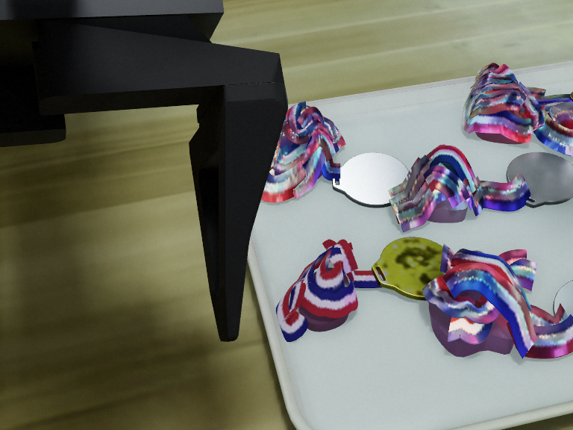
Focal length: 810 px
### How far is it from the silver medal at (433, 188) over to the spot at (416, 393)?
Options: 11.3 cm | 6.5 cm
11.3 cm

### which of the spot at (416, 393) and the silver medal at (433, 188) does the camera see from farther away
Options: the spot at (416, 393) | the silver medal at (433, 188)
the silver medal at (433, 188)

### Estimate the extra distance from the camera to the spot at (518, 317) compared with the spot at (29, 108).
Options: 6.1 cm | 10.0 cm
10.0 cm

